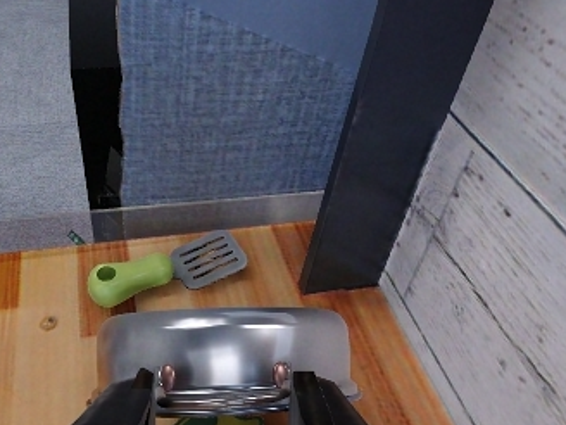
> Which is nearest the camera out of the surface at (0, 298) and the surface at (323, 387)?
surface at (323, 387)
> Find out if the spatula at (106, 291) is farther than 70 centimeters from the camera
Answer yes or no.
No.
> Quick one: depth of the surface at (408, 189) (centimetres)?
27.6
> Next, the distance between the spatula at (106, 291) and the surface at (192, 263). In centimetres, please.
5.6
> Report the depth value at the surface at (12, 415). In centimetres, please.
23.5
